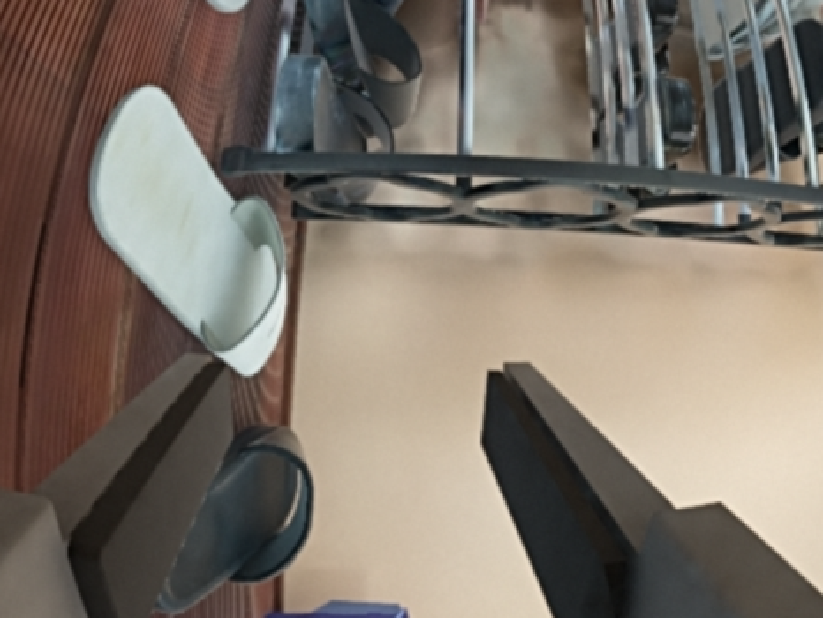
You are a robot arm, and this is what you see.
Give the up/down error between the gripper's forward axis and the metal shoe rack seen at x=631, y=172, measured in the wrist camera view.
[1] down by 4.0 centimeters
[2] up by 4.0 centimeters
2
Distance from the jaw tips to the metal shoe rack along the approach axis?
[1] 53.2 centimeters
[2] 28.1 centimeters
2
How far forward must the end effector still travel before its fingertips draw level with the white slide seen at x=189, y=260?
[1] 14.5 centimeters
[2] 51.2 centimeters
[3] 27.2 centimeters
3
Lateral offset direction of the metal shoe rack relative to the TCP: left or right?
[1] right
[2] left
1
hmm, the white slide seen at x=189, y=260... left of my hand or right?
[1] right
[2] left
2
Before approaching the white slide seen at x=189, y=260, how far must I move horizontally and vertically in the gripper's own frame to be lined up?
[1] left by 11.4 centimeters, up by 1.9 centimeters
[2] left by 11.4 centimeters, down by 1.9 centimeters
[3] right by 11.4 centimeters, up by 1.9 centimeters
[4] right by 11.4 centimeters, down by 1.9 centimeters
2
